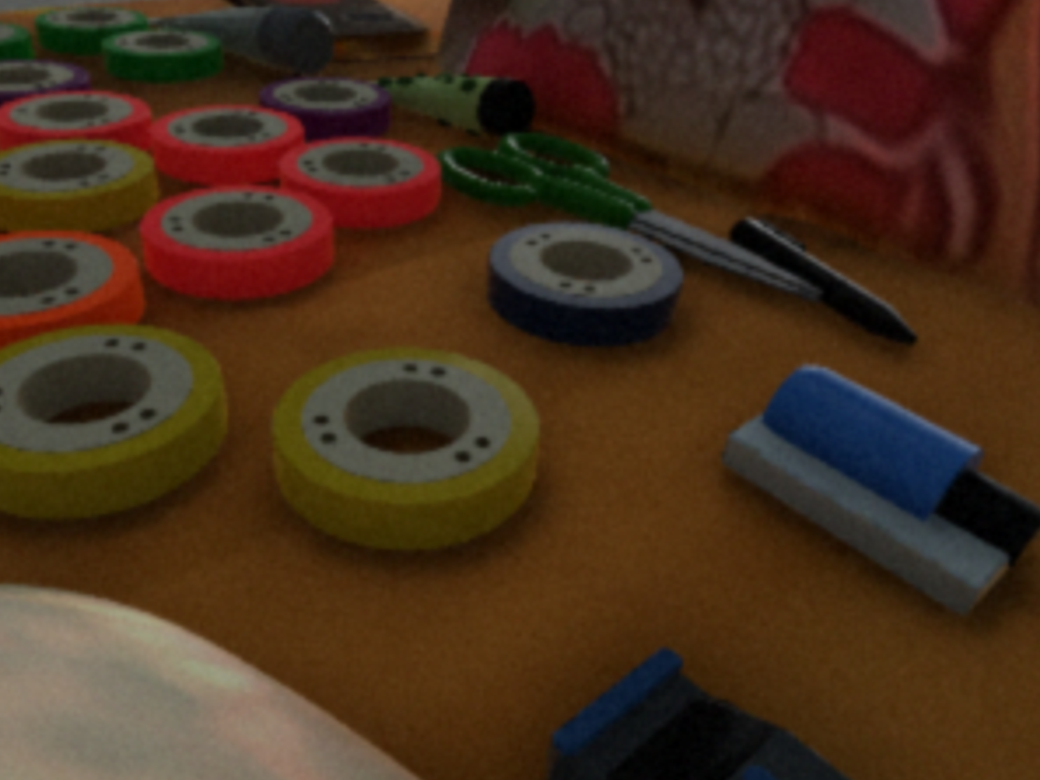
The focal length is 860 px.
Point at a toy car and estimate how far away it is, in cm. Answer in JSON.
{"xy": [635, 774], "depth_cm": 10.6}
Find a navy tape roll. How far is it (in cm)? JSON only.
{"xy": [611, 302], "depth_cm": 21.4}
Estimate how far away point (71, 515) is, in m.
0.157
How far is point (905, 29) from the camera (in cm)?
25.3
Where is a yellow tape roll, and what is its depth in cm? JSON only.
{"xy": [477, 487], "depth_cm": 15.4}
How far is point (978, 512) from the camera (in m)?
0.154
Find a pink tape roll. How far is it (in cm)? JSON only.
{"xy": [222, 253], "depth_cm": 22.4}
